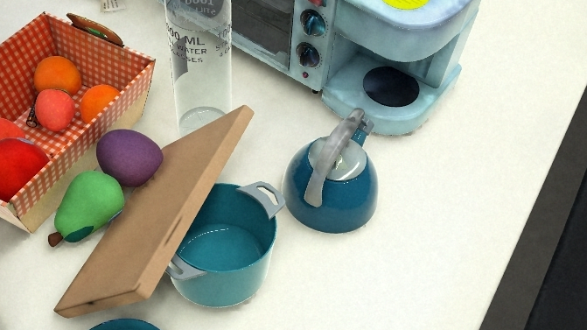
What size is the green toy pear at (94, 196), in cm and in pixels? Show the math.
Actual size ≈ 8.4 cm
Endpoints: (54, 223), (118, 182)
Size in the image = √((118 − 54)² + (223 − 182)²) = 76 px
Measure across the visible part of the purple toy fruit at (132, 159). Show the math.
Actual size ≈ 7.6 cm
Endpoints: (102, 136), (153, 175)
Size in the image = √((153 − 102)² + (175 − 136)²) = 64 px
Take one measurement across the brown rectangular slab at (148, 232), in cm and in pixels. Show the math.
Actual size ≈ 25.9 cm
Endpoints: (96, 311), (228, 112)
Size in the image = √((228 − 96)² + (311 − 112)²) = 239 px
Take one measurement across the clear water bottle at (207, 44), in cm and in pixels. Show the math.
Actual size ≈ 7.1 cm
Endpoints: (168, 46), (230, 43)
Size in the image = √((230 − 168)² + (46 − 43)²) = 62 px
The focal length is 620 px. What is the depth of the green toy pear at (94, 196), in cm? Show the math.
Depth = focal length × actual size / size in the image = 620 × 8.4 / 76 = 68.5 cm
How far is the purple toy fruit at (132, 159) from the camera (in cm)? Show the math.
Depth = focal length × actual size / size in the image = 620 × 7.6 / 64 = 73.6 cm
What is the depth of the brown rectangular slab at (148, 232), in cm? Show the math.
Depth = focal length × actual size / size in the image = 620 × 25.9 / 239 = 67.2 cm
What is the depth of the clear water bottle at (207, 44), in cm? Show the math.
Depth = focal length × actual size / size in the image = 620 × 7.1 / 62 = 71.0 cm
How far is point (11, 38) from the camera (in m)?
0.784
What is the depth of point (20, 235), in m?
0.724
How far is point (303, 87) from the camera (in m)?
0.919
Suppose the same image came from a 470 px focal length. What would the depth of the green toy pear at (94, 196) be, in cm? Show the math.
Depth = focal length × actual size / size in the image = 470 × 8.4 / 76 = 51.9 cm
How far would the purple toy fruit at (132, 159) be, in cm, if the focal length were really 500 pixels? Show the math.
Depth = focal length × actual size / size in the image = 500 × 7.6 / 64 = 59.4 cm
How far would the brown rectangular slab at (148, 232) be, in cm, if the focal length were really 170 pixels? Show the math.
Depth = focal length × actual size / size in the image = 170 × 25.9 / 239 = 18.4 cm
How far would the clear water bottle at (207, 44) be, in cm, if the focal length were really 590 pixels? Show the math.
Depth = focal length × actual size / size in the image = 590 × 7.1 / 62 = 67.6 cm
